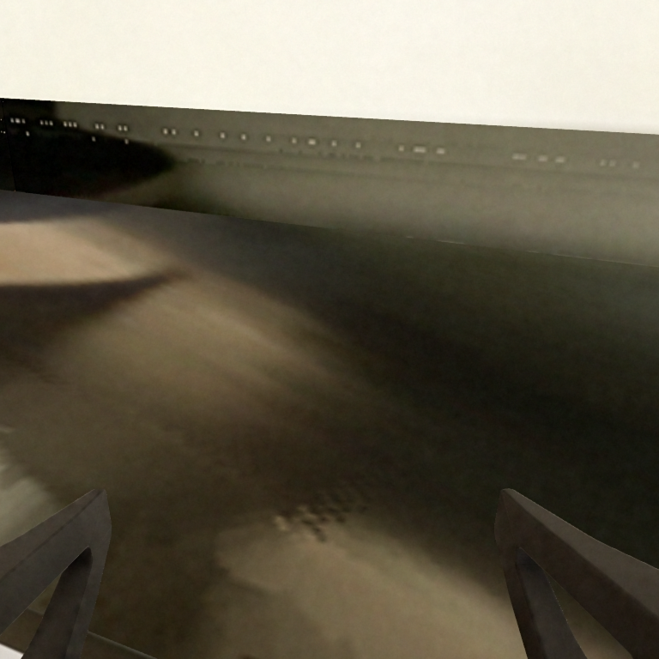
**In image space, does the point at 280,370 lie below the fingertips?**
No.

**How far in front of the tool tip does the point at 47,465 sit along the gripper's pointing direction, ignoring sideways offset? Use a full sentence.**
The point at 47,465 lies ahead of the gripper tips, along the gripper axis, by 83 mm.

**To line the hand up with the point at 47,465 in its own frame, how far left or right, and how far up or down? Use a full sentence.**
The alignment correction needed for the point at 47,465 in the gripper's own frame is 105 mm left and 49 mm down.

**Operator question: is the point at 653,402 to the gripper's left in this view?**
no

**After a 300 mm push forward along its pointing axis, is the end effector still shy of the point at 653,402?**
no

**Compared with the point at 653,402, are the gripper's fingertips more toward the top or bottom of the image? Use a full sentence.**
The gripper's fingertips are nearer the bottom of the image than the point at 653,402.

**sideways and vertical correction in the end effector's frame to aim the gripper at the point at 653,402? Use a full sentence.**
The sideways and vertical offset from the gripper's axis to the point at 653,402 is 179 mm right and 54 mm down.

